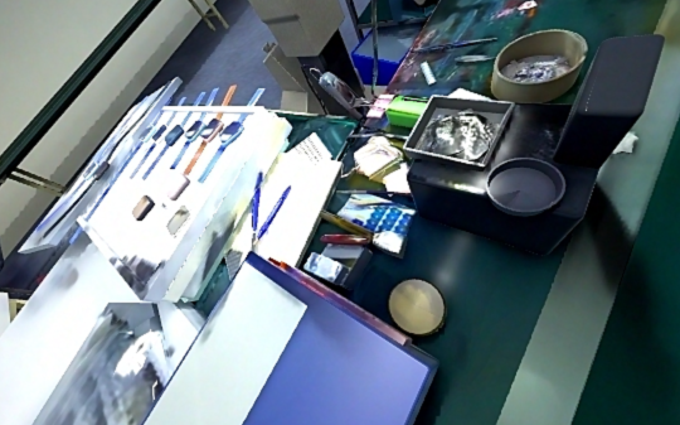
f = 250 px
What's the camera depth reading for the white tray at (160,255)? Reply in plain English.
The camera sees the white tray at (160,255) at a depth of 364 mm.
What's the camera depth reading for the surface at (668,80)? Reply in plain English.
The camera sees the surface at (668,80) at a depth of 304 mm.
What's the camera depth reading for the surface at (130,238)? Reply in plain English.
The camera sees the surface at (130,238) at a depth of 418 mm.
